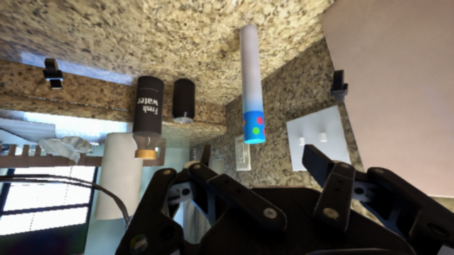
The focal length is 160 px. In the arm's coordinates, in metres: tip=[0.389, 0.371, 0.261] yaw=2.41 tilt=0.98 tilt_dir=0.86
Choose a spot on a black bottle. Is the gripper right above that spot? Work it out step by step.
Black bottle: pixel (154, 95)
Where the gripper would land: above the image
Gap right in the image ≈ -0.216 m
Gap up in the image ≈ -0.244 m
Image right, in the arm's axes = (cos(yaw), sin(yaw)) = (cos(2.41), sin(2.41)) = (-0.744, 0.668)
Image up, in the arm's axes = (-sin(yaw), cos(yaw)) = (-0.668, -0.744)
Move = gap right × image right + gap up × image up = -0.216 × (-0.744, 0.668) + (-0.244) × (-0.668, -0.744) = (0.324, 0.037) m
New position = tip + move = (0.389, 0.371) + (0.324, 0.037) = (0.713, 0.408) m
Length of the move = √(0.324² + 0.037²) = 0.326 m
Lined up (within 0.02 m)? 0.326 ≥ 0.02, so no
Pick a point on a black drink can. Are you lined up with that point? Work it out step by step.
Black drink can: pixel (186, 112)
Where the gripper would land: above the image
Gap right in the image ≈ -0.132 m
Gap up in the image ≈ -0.250 m
Image right, in the arm's axes = (cos(yaw), sin(yaw)) = (cos(2.41), sin(2.41)) = (-0.744, 0.668)
Image up, in the arm's axes = (-sin(yaw), cos(yaw)) = (-0.668, -0.744)
Move = gap right × image right + gap up × image up = -0.132 × (-0.744, 0.668) + (-0.250) × (-0.668, -0.744) = (0.265, 0.098) m
New position = tip + move = (0.389, 0.371) + (0.265, 0.098) = (0.654, 0.469) m
Length of the move = √(0.265² + 0.098²) = 0.283 m
Lined up (within 0.02 m)? 0.283 ≥ 0.02, so no
